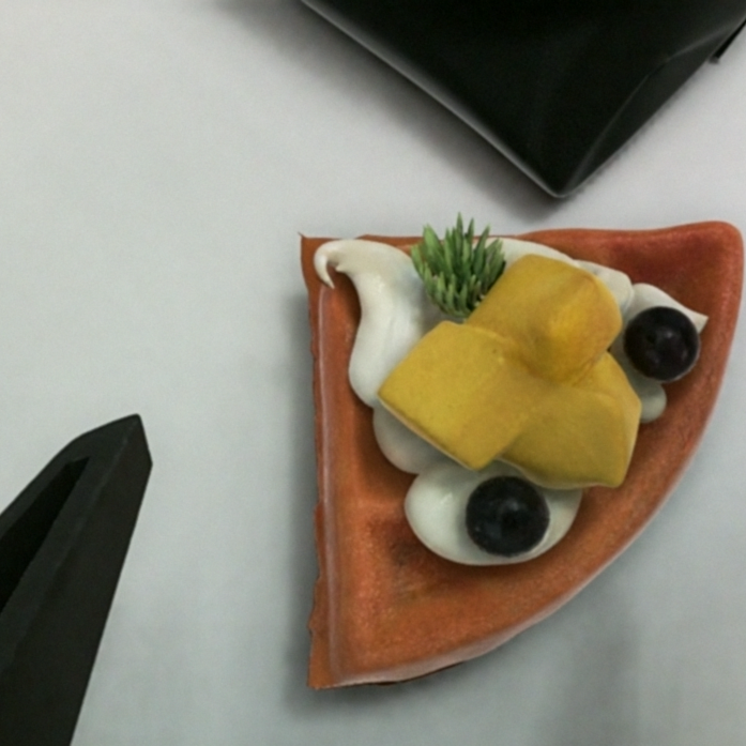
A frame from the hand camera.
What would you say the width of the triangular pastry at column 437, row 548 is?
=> approx. 6.8 cm
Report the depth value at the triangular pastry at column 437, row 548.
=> approx. 14.9 cm
